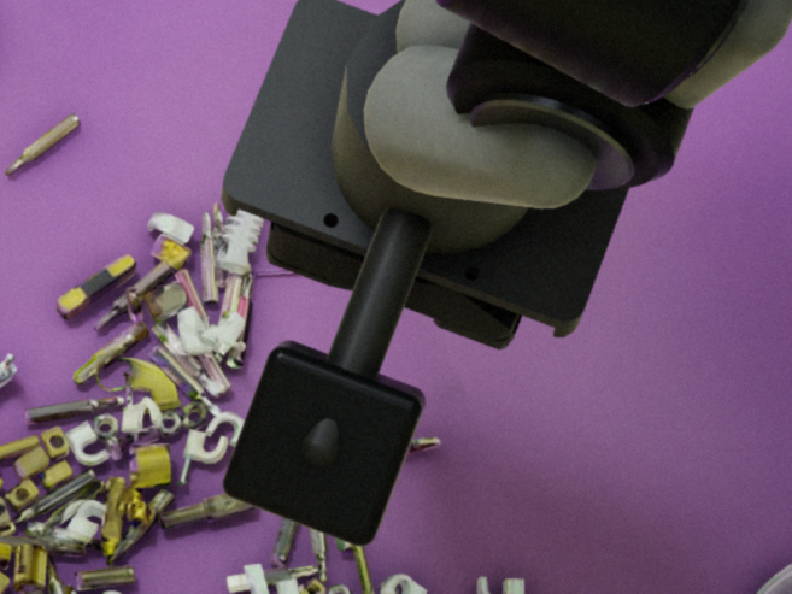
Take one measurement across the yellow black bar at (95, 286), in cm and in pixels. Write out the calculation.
Actual size ≈ 2.9 cm
Opposite edges: (57, 312), (134, 261)
Apparent size = √((134 − 57)² + (312 − 261)²) = 92 px
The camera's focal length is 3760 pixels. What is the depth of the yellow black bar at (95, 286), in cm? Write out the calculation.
Distance from the camera = focal length × actual size ÷ apparent size = 3760 × 2.9 ÷ 92 = 118.5 cm
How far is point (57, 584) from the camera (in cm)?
113.1
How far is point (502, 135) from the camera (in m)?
0.901
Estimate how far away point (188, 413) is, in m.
1.155
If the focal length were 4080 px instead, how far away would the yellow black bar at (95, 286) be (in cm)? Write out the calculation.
Distance from the camera = focal length × actual size ÷ apparent size = 4080 × 2.9 ÷ 92 = 128.6 cm
